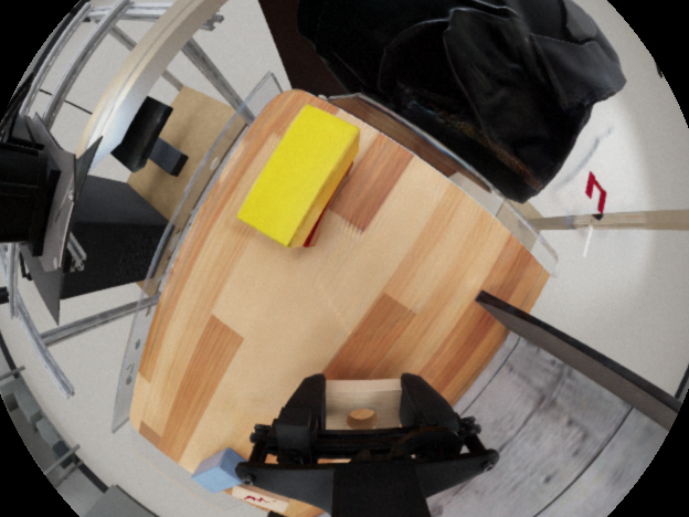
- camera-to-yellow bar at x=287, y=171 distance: 0.10 m
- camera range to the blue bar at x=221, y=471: 0.15 m
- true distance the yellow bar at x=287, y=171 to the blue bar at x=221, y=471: 0.24 m
